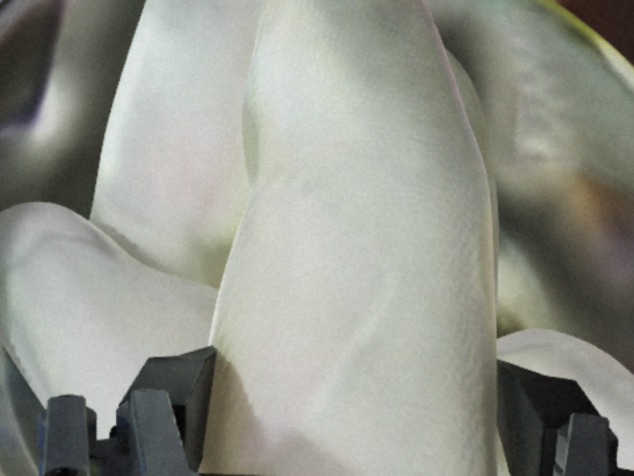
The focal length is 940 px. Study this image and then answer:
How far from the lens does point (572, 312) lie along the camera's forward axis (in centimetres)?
43.6

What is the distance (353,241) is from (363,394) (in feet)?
0.14

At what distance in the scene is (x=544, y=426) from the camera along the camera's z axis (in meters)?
0.17

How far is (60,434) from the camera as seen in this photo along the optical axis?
0.14 metres

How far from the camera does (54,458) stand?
0.13 meters

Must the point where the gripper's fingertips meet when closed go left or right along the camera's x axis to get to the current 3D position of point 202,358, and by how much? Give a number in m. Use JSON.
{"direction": "left", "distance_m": 0.033}

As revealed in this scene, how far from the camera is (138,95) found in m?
0.34

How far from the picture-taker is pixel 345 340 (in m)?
0.19

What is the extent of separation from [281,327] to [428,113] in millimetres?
82

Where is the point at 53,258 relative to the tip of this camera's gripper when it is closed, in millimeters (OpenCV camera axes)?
(-95, -23, 73)

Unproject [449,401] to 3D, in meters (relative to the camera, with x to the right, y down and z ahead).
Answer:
(0.026, 0.032, 0.186)

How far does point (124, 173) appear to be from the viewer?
33.7cm

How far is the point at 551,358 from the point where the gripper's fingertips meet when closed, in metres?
0.15

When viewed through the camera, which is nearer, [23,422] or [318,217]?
[318,217]

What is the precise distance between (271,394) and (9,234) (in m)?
0.17

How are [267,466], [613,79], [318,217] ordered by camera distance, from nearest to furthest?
[267,466] < [318,217] < [613,79]

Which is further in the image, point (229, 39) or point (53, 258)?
point (229, 39)

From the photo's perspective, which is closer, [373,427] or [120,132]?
[373,427]

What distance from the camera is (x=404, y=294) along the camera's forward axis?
20.3 cm

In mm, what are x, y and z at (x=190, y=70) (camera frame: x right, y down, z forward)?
(-44, -58, 325)

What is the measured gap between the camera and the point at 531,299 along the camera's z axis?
0.45 meters

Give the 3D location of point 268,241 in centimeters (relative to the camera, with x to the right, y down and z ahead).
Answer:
(-1.1, 0.1, 21.9)

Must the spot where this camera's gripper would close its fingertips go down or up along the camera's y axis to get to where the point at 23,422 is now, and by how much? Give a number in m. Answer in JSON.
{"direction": "down", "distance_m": 0.040}

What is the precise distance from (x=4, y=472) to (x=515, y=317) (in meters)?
0.25

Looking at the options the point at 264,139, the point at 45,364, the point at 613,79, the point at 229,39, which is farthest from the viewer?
the point at 613,79

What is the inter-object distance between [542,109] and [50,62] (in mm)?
217

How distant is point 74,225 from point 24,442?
8.7cm
